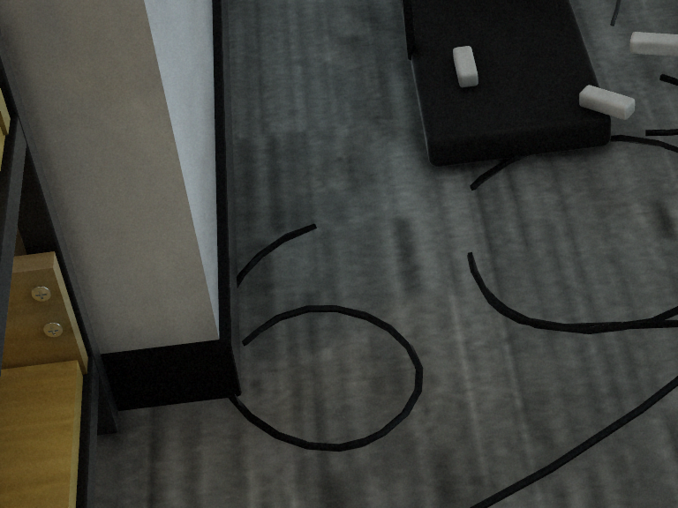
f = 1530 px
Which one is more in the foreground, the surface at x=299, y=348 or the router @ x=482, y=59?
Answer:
The nearer one is the surface at x=299, y=348.
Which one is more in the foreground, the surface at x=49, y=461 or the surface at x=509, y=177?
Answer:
The nearer one is the surface at x=49, y=461.
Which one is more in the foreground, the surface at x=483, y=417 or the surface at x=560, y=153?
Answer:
The nearer one is the surface at x=483, y=417.
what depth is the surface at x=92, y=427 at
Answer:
Somewhere near 97.5 cm.
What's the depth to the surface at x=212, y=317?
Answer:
104.3 cm from the camera.
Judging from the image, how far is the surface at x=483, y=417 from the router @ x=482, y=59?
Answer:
Close to 38.5 cm.
